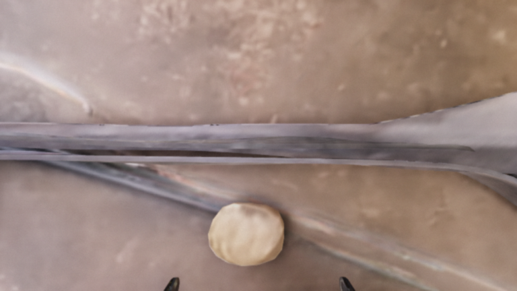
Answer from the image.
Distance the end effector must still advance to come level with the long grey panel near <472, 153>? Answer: 0.036 meters.
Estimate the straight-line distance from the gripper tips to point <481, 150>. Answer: 0.141 meters.
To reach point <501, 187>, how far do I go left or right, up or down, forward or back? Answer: Right: 0.163 meters, up: 0.018 meters, forward: 0.042 meters.
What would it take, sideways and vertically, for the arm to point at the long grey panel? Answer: Right: 0.123 meters, up: 0.049 meters.
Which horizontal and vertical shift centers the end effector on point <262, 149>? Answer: Right: 0.002 meters, up: 0.036 meters.
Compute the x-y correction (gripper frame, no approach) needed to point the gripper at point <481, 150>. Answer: Right: 0.126 meters, up: 0.051 meters.
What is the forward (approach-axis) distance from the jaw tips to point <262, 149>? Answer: 0.062 meters.
